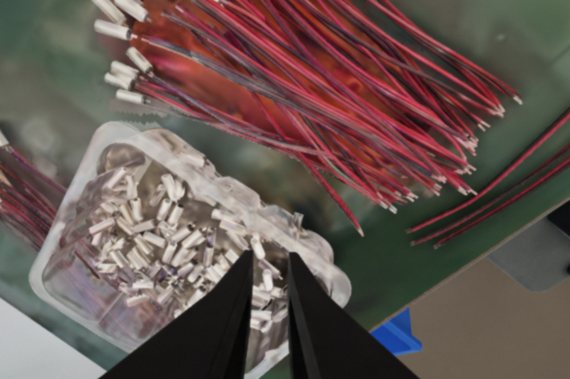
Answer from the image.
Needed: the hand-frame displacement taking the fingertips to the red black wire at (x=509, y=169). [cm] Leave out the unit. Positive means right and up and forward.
(11.1, 1.9, 4.6)

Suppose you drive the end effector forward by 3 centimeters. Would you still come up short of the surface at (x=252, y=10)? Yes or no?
yes

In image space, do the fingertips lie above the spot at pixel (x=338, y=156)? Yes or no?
no

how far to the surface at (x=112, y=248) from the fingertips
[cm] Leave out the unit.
11.7

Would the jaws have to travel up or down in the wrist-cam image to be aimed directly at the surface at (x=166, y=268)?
down

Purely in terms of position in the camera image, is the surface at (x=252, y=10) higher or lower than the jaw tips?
higher

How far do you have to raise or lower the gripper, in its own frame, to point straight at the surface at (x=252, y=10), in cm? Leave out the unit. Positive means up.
8.6

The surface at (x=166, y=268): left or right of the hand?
left

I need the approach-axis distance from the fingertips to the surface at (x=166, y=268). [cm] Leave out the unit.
6.1

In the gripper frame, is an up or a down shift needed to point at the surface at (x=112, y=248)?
down

